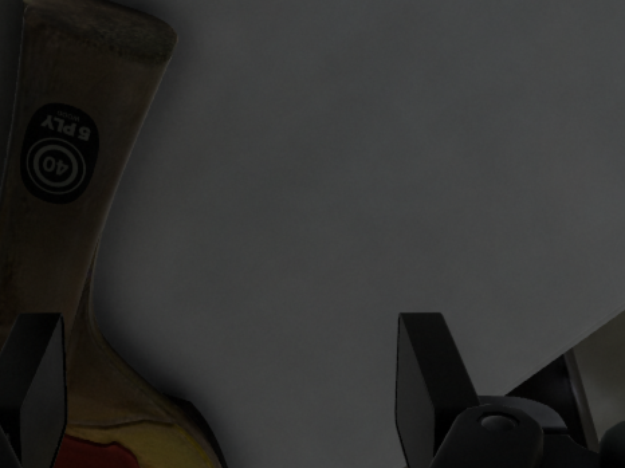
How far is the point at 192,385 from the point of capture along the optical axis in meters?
0.296

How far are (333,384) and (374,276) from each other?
0.113 ft

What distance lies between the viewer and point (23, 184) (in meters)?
0.242

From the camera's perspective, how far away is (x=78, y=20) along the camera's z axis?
228 mm

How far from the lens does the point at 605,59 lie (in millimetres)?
245

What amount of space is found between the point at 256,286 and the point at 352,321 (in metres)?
0.025

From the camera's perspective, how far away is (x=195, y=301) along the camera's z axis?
283mm

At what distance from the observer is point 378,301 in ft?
0.919

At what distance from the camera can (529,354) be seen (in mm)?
286

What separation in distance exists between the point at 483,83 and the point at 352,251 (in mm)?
53

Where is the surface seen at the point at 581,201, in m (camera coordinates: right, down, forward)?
(0.062, -0.008, 0.263)

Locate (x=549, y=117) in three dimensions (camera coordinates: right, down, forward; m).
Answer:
(0.053, -0.026, 0.253)

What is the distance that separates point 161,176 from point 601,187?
102 millimetres

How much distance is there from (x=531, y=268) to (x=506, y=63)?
0.054m

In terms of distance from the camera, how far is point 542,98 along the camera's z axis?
0.251 metres

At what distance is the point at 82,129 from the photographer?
23.3cm

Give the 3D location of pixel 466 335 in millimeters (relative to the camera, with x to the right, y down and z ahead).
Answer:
(38, 25, 284)
